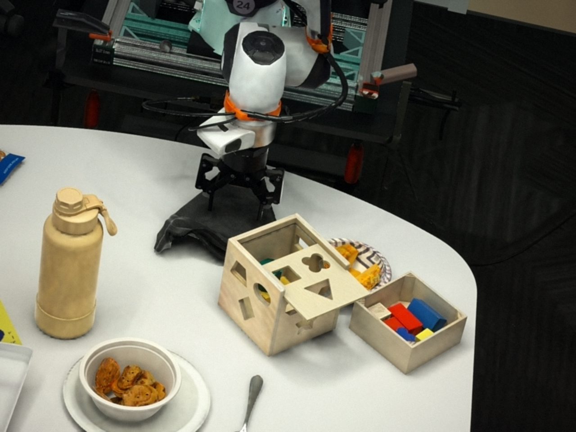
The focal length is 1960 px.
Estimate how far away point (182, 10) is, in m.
3.612
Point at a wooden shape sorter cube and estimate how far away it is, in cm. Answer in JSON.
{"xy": [241, 296], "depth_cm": 310.0}
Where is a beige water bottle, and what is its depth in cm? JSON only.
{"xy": [64, 300], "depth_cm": 300.1}
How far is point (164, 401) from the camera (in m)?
2.898
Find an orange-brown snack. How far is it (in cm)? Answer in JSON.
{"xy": [105, 389], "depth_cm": 295.6}
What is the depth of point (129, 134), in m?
3.472
